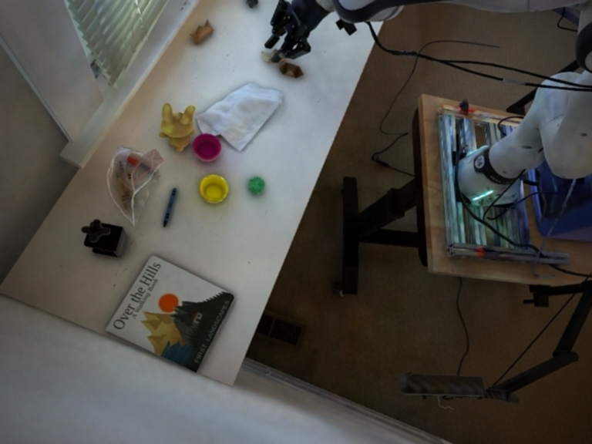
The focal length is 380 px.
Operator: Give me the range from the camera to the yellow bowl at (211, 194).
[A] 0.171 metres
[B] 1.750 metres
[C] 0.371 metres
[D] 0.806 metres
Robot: D
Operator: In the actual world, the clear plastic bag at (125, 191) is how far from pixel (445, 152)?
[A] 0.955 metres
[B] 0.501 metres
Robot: A
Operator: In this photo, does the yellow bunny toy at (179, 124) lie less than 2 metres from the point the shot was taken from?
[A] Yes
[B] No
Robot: A
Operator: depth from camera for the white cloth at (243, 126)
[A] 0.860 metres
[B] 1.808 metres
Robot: A
